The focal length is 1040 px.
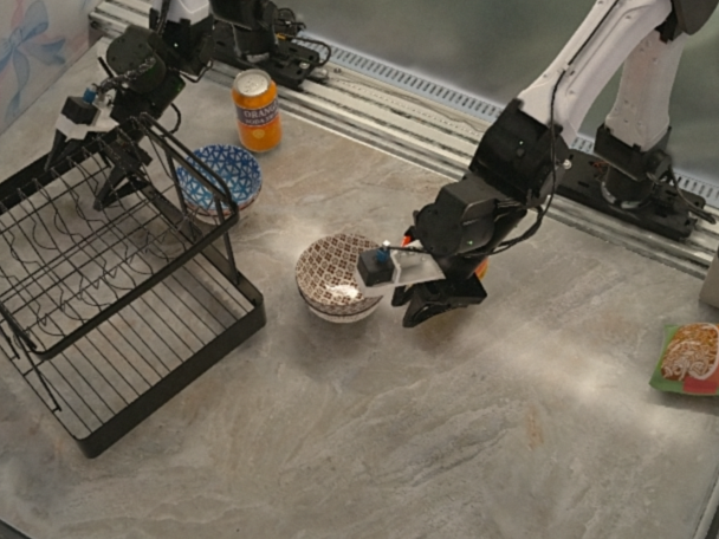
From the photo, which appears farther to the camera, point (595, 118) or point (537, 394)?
point (595, 118)

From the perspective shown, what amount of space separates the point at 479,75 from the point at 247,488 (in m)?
0.74

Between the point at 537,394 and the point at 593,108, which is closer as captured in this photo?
the point at 537,394

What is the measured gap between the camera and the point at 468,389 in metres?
1.29

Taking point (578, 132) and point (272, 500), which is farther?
point (578, 132)

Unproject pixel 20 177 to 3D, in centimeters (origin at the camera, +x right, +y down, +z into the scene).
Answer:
(-47.1, -12.7, 143.1)

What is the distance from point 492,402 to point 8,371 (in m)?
0.61

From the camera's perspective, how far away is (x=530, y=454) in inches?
48.67

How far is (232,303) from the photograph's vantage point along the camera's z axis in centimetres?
137.3

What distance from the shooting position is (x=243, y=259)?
1.41m

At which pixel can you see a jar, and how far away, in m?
[714,291], 1.319 m

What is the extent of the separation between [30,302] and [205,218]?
0.831ft

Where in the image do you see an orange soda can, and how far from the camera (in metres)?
(252,101), 1.433 metres

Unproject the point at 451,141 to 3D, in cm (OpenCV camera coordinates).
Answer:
(13.4, -18.8, 152.4)

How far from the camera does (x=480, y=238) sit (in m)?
1.05

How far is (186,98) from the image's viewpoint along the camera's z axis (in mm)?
1595

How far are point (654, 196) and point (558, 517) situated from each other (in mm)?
465

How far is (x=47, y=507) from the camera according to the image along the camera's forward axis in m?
1.22

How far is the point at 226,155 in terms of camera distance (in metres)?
1.44
